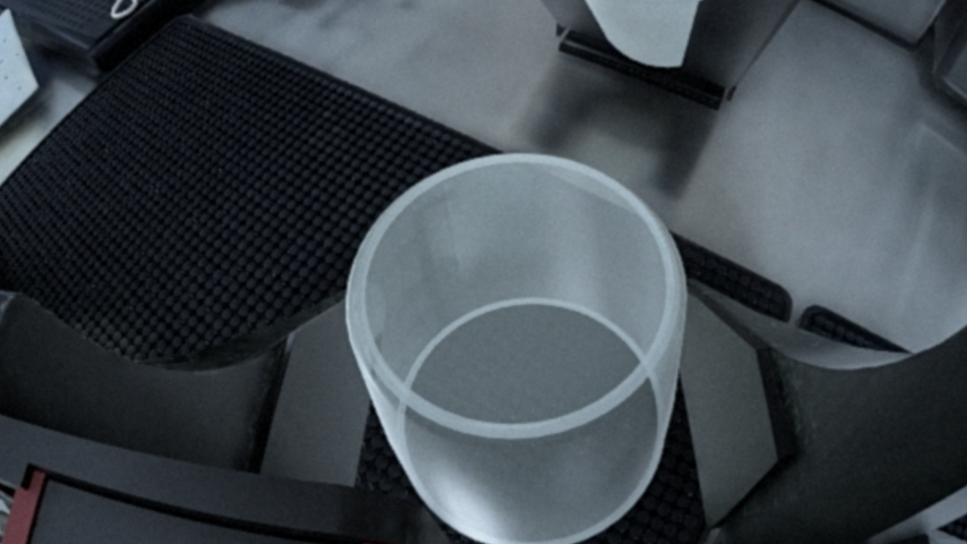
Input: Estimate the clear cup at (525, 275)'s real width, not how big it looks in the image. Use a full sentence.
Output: The clear cup at (525, 275) has a width of 2.5 in.
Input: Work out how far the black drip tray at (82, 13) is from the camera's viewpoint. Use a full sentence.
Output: The distance from the camera to the black drip tray at (82, 13) is 13.5 in.
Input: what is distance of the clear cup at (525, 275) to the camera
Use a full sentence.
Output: The clear cup at (525, 275) sits 4.2 in from the camera.
